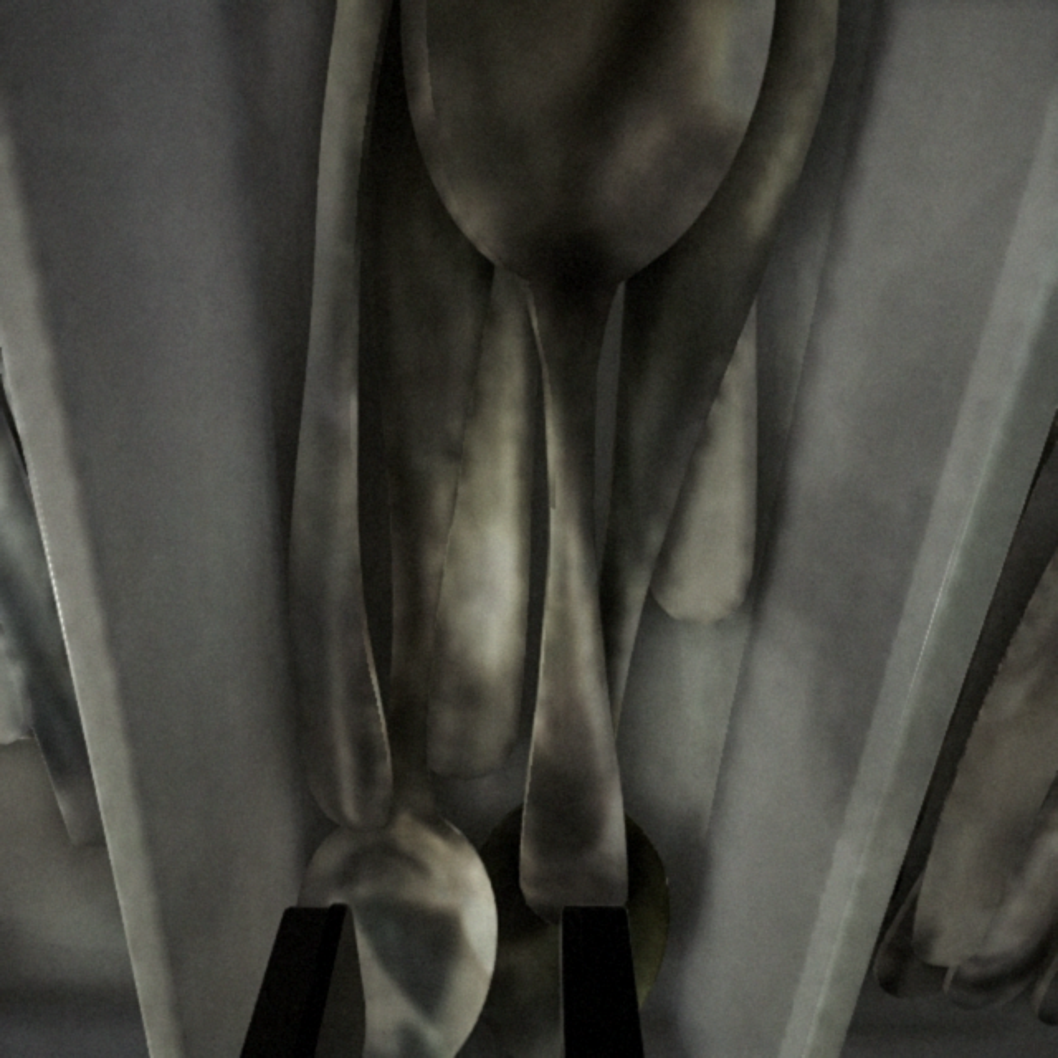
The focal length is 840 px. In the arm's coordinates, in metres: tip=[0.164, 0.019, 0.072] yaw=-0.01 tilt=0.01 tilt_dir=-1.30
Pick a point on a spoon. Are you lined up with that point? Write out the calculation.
Spoon: pixel (617, 139)
Where the gripper would land: (481, 703)
Offset right in the image ~ 0.017 m
Offset up in the image ~ 0.084 m
Image right, in the arm's axes = (cos(yaw), sin(yaw)) = (cos(-0.01), sin(-0.01)) = (1.000, -0.010)
Image up, in the arm's axes = (-sin(yaw), cos(yaw)) = (0.010, 1.000)
Move = offset right * image right + offset up * image up = 0.017 * (1.000, -0.010) + 0.084 * (0.010, 1.000) = (0.018, 0.084) m
Goal = tip + move = (0.164, 0.019) + (0.018, 0.084) = (0.182, 0.103) m
Length of the move = sqrt(0.018**2 + 0.084**2) = 0.086 m
Lined up (within 0.02 m)? 0.086 >= 0.02, so no
